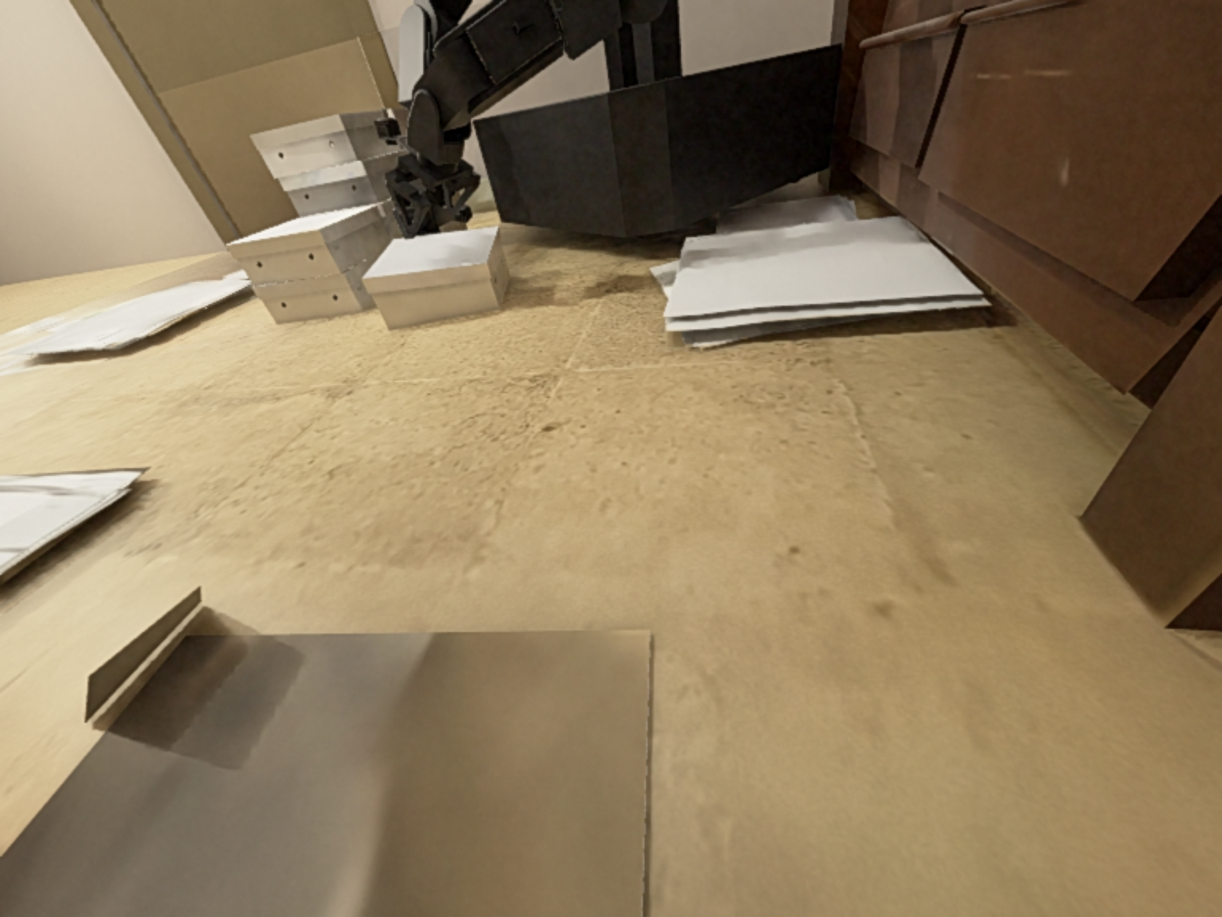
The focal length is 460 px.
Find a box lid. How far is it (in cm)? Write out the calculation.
Location: (444, 261)
Edge pixels: (370, 268), (499, 252)
Apparent span = √((499 - 370)² + (268 - 252)²) = 130 px
True span ≈ 21.1 cm
Distance from the camera = focal length × true span / apparent span = 460 × 21.1 / 130 = 74.7 cm
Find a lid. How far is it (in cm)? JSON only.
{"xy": [315, 284], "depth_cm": 86.5}
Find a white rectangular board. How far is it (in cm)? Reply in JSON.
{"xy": [874, 263], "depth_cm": 57.6}
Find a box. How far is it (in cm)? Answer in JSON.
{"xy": [317, 257], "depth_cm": 83.2}
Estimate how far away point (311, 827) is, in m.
0.223
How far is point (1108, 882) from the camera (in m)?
0.169
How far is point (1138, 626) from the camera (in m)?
0.235
